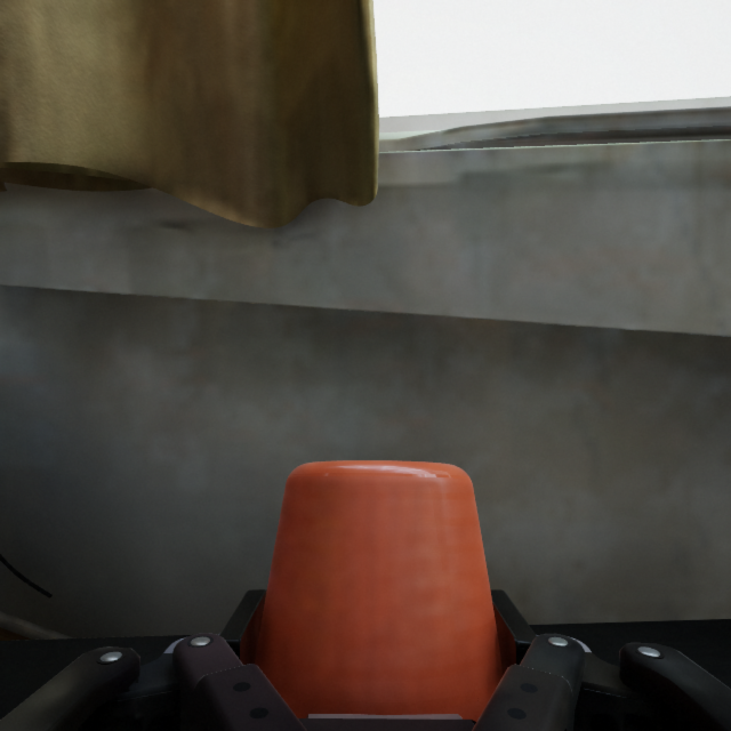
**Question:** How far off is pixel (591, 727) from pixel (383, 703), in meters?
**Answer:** 0.045 m

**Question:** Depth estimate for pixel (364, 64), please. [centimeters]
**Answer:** 31.9 cm

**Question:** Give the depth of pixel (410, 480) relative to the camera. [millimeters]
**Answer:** 135 mm

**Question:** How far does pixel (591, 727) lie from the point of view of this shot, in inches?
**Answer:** 4.4 in

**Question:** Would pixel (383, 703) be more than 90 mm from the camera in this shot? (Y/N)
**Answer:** Y

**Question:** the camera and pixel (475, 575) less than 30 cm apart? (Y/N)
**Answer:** Y

